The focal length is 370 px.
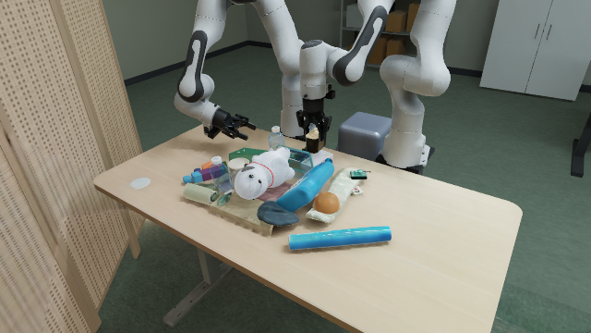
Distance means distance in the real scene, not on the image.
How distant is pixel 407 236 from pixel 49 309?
136.1 centimetres

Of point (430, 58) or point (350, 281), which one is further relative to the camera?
point (430, 58)

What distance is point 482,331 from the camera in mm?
823

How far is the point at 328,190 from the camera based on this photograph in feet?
4.281

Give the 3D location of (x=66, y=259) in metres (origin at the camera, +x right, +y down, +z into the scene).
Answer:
(-0.916, 0.372, 1.497)

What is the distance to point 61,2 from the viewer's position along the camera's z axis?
58.52 inches

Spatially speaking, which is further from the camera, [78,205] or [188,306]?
[188,306]

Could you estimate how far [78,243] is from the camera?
1.581 m

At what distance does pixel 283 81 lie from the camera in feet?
5.182

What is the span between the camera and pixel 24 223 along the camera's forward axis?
1.298 m

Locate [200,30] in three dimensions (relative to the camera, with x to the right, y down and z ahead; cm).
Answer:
(-34.4, -49.5, 135.6)

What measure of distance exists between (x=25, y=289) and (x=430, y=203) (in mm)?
1435

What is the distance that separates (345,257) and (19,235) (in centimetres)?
111.6

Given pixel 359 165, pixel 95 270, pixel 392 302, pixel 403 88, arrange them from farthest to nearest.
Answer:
pixel 95 270 > pixel 359 165 > pixel 403 88 > pixel 392 302

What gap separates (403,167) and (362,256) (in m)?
0.493

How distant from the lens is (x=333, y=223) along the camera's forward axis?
1.151m

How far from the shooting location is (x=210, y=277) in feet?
6.080

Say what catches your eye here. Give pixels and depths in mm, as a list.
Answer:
- long whitish pouch (343, 181): 1301 mm
- blue cylindrical tube (319, 236): 1039 mm
- blue pump bottle (318, 176): 1185 mm
- white plush toy (267, 176): 1201 mm
